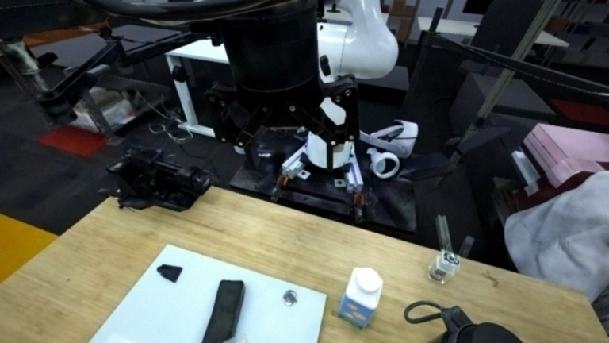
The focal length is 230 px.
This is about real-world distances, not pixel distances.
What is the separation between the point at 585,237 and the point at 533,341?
30.9 cm

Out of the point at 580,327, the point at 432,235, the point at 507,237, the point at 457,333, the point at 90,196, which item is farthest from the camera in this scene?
the point at 90,196

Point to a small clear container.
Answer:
(437,273)

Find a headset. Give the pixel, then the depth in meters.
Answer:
(400, 148), 0.842 meters

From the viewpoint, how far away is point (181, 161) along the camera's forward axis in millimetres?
1924

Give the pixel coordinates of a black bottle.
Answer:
[455, 325]

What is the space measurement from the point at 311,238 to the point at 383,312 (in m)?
0.222

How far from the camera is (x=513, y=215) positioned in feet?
2.552

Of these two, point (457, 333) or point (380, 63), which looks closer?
point (457, 333)

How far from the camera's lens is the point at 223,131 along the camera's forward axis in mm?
243

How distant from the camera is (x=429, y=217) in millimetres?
1613

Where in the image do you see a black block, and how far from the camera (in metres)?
(226,295), 0.463 metres

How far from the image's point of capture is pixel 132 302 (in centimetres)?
47.4

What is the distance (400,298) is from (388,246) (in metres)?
0.122

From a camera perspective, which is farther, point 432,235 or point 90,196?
point 90,196

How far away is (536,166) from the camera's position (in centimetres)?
86.0

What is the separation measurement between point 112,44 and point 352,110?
1.755ft

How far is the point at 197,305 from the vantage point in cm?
47.5

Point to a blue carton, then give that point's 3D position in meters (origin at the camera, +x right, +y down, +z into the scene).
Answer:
(358,311), at (0.094, 0.247, 0.413)

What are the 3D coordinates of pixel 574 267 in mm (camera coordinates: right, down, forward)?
(659, 235, 572)

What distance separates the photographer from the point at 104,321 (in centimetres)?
45.1

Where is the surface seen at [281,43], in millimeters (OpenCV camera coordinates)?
(-16, -87, 158)
